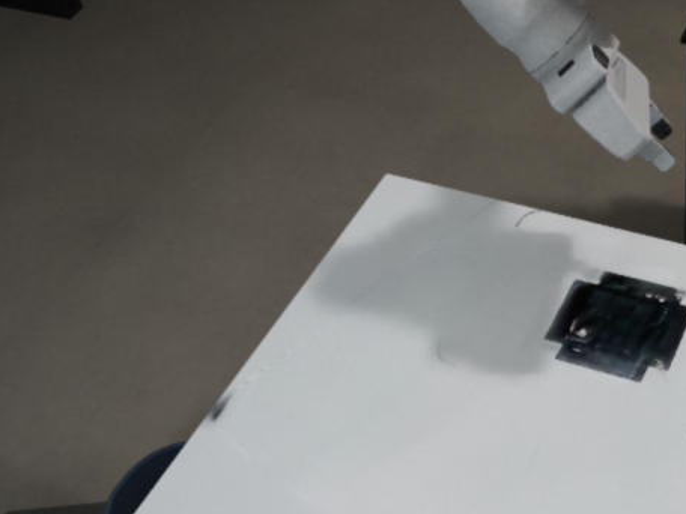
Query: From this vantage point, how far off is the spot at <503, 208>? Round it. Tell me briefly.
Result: About 5ft from the camera.
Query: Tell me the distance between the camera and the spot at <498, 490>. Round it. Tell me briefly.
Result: The spot at <498, 490> sits about 4ft away.
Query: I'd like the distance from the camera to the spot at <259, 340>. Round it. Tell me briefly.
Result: Somewhere near 8ft.
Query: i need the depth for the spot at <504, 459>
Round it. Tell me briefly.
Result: The camera is 4ft from the spot at <504, 459>.
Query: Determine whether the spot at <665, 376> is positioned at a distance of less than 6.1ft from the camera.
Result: Yes.
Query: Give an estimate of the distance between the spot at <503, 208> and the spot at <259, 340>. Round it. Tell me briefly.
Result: About 3ft, straight-line.
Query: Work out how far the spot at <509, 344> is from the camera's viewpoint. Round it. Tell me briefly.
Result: Estimated at 4ft.
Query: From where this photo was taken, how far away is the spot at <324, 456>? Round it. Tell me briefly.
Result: I'd say 4ft.
